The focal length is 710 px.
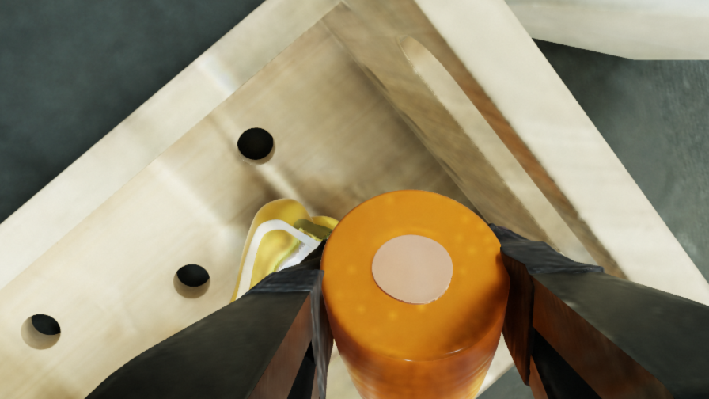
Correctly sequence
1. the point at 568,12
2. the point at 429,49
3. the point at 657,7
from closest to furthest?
the point at 429,49, the point at 657,7, the point at 568,12

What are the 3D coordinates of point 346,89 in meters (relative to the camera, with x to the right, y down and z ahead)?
(-0.002, -0.036, 0.232)

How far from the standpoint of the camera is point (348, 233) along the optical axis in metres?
0.133

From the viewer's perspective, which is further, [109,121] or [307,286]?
[109,121]

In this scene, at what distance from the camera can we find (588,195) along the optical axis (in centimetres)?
12.6

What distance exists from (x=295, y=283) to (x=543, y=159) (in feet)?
0.158

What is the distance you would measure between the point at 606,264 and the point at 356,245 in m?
0.049

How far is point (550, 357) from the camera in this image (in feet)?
0.401

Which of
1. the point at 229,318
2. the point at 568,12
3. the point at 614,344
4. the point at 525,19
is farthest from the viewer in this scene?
the point at 525,19

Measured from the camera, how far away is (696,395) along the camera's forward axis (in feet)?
0.235

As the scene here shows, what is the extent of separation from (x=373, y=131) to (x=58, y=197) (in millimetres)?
104

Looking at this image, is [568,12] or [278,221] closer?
[568,12]

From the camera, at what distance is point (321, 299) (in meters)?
0.127

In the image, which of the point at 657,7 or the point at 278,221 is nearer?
the point at 657,7

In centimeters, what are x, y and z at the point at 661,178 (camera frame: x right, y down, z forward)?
(11.8, -0.8, 27.1)

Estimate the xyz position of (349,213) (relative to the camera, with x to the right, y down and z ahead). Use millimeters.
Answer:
(-1, 3, 136)

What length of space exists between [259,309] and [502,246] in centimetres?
4.6

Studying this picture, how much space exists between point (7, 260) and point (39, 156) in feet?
0.244

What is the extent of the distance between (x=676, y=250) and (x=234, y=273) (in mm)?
147

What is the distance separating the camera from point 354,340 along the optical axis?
4.70 inches

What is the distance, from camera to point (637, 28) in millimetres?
179

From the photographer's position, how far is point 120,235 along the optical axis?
0.752ft

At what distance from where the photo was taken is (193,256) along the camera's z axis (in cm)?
23.4
